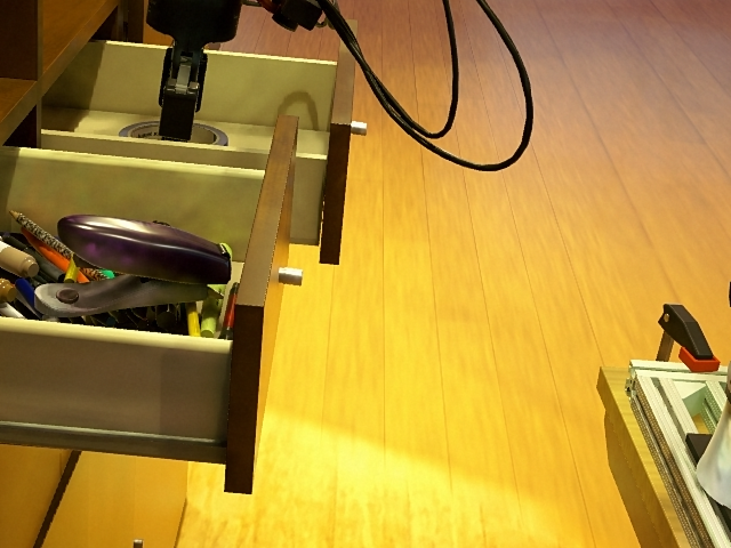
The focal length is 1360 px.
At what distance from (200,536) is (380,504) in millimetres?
349

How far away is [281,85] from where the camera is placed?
4.481 feet

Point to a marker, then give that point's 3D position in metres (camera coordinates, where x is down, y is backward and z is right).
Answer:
(7, 254), at (-0.014, -0.955, -0.252)

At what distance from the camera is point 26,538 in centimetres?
106.2

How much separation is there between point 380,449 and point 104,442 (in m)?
1.922

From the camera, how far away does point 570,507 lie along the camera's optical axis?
8.408 feet

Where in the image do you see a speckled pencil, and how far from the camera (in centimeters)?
[58,248], 98.7 centimeters

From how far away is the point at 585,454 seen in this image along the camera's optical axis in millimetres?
2746

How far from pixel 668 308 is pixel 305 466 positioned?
1229 mm

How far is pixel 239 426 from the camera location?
2.504 feet

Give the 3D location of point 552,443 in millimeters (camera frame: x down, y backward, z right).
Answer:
(346, -2775, 381)

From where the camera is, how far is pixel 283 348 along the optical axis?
120.13 inches

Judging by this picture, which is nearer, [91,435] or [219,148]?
[91,435]

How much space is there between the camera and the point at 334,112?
1.081 m

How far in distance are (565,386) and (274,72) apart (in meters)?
1.792

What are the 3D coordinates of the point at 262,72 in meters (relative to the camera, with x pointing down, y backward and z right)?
(-0.202, -1.361, -0.104)

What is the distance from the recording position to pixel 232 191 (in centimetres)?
103.8

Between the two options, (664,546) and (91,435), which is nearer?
(91,435)
